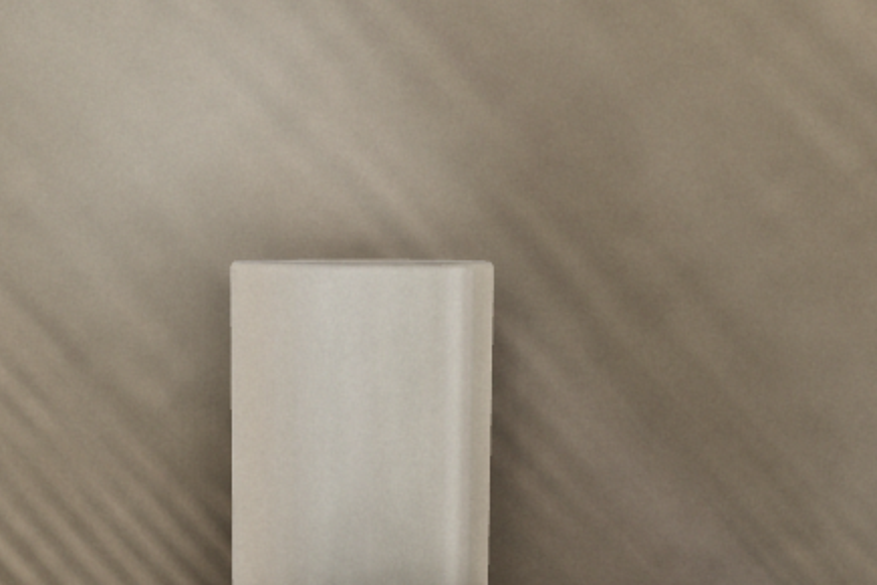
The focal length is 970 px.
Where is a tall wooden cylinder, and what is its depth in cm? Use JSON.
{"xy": [321, 503], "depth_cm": 9.7}
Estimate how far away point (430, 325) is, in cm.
9.6
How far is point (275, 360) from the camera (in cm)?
9.9
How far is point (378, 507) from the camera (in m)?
0.097
